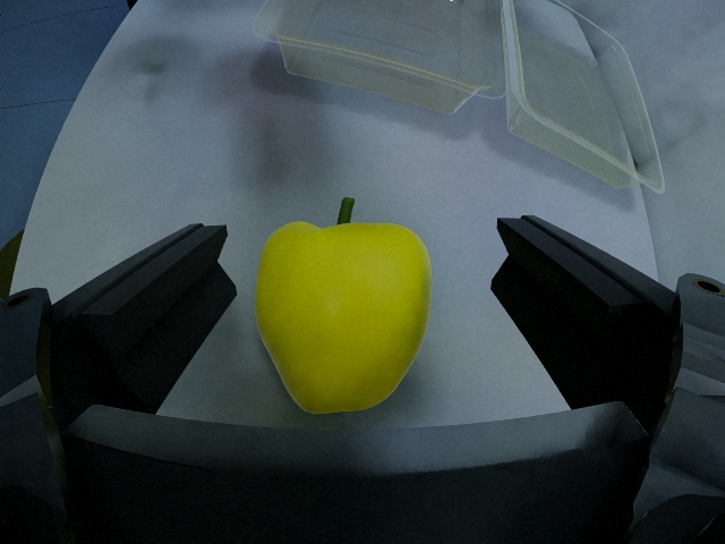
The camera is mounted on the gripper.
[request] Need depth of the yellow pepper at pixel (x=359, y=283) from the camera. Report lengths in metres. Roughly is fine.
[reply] 0.13
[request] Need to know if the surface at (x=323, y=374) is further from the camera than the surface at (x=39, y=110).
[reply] no
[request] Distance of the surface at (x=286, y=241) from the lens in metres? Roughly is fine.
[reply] 0.13
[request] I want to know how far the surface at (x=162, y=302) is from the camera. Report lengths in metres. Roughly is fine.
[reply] 0.07
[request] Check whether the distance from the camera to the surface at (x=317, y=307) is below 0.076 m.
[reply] no
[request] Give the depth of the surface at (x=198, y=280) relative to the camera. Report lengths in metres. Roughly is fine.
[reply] 0.09
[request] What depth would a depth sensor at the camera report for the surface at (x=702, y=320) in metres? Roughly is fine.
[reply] 0.03
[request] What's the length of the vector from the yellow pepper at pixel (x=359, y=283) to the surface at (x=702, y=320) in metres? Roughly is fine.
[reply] 0.11
